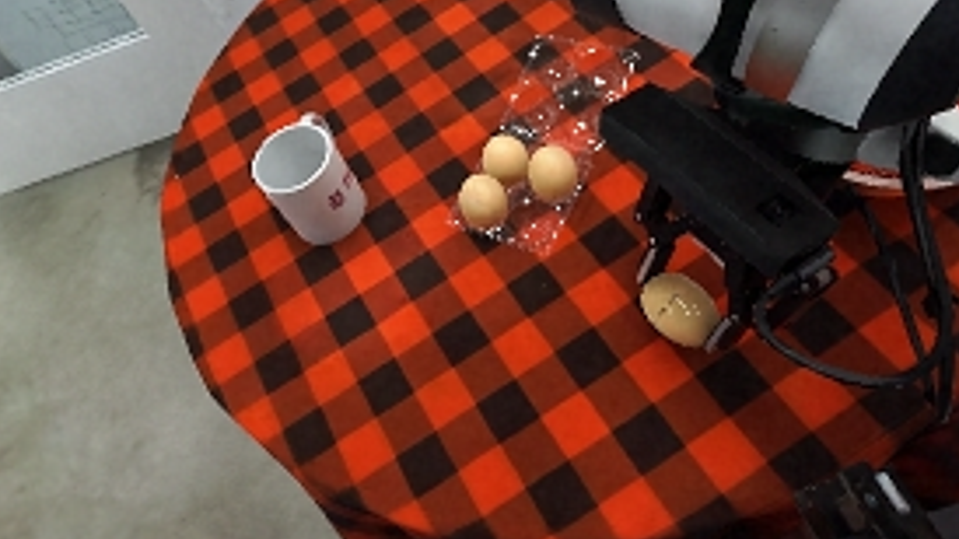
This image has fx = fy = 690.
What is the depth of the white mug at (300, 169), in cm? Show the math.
Physical size ≈ 12.5 cm
Edge pixels: (279, 129), (338, 241)
Apparent size = √((338 − 279)² + (241 − 129)²) = 127 px
Distance = focal length × physical size ÷ apparent size = 690 × 12.5 ÷ 127 = 67.9 cm
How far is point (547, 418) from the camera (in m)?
0.566
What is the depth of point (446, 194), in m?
0.707
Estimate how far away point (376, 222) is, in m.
0.713
